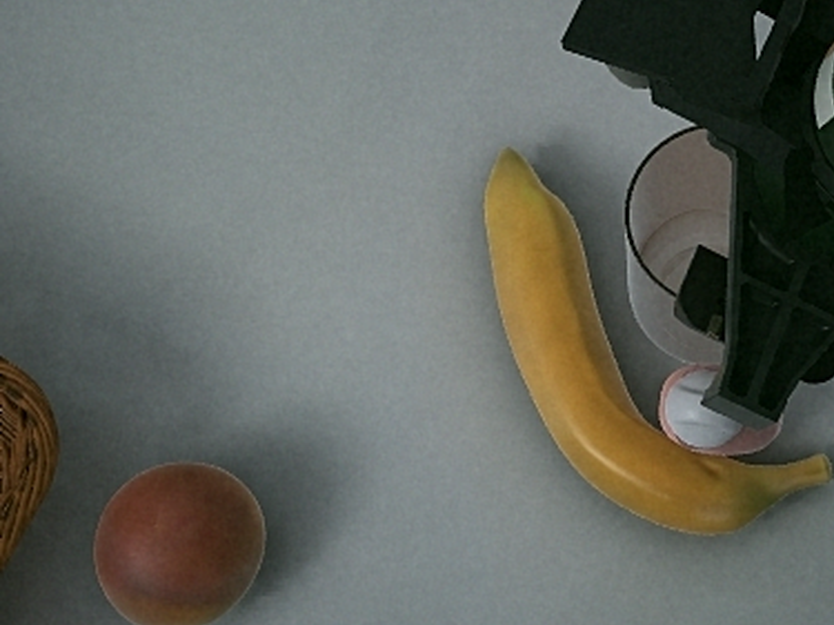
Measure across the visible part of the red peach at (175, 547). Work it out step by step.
Real span ~ 6.7 cm
Opposite edges: (115, 608), (241, 482)
Apparent span = sqrt((241 - 115)**2 + (608 - 482)**2) = 178 px
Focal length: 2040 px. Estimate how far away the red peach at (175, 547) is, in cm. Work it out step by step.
Depth = focal length * real span / apparent span = 2040 * 6.7 / 178 = 76.8 cm
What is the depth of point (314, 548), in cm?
83.0
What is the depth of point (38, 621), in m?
0.829
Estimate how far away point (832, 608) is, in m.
0.807
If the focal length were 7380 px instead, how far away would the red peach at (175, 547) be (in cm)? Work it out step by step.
Depth = focal length * real span / apparent span = 7380 * 6.7 / 178 = 277.8 cm
